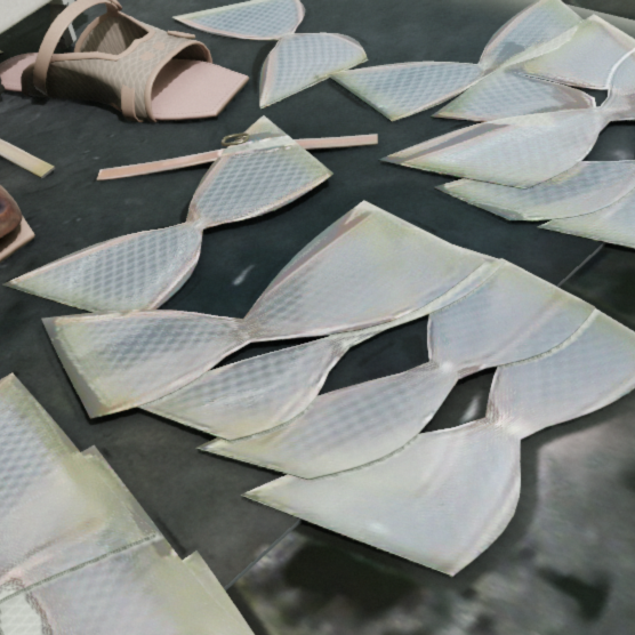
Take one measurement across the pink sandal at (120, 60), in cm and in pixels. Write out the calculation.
Real span ≈ 15.6 cm
Endpoints: (42, 41), (240, 89)
Apparent span = sqrt((240 - 42)^2 + (89 - 41)^2) = 204 px
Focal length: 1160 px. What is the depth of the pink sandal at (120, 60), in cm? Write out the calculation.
Depth = focal length * real span / apparent span = 1160 * 15.6 / 204 = 88.7 cm
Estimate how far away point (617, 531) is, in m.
0.51
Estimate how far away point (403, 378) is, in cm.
59.7
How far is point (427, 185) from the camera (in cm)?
74.7
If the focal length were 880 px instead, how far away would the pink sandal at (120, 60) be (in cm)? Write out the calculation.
Depth = focal length * real span / apparent span = 880 * 15.6 / 204 = 67.3 cm
